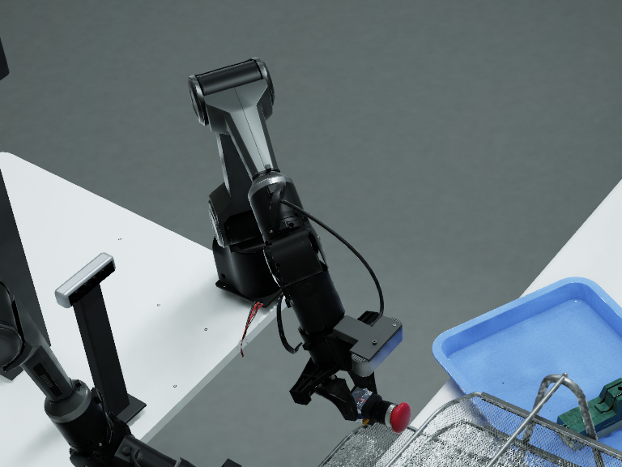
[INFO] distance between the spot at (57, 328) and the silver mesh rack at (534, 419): 0.79 meters
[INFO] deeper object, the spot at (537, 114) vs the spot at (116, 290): the spot at (537, 114)
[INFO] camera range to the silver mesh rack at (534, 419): 1.91 meters
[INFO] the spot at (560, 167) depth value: 3.77 meters
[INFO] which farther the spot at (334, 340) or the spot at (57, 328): the spot at (57, 328)
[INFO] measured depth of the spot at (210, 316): 2.37 meters
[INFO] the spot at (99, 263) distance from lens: 2.08 meters
